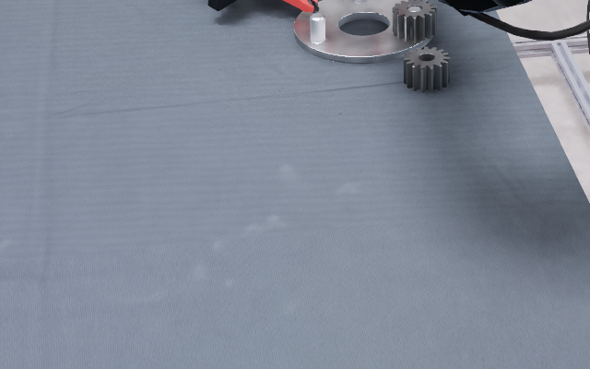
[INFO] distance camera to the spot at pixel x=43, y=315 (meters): 1.14
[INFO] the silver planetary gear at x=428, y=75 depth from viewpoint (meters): 1.39
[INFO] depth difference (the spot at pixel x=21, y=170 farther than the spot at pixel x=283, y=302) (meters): 0.18
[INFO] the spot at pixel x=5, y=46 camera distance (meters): 1.52
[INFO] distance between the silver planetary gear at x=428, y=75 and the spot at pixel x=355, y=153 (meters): 0.13
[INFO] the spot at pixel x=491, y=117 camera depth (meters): 1.35
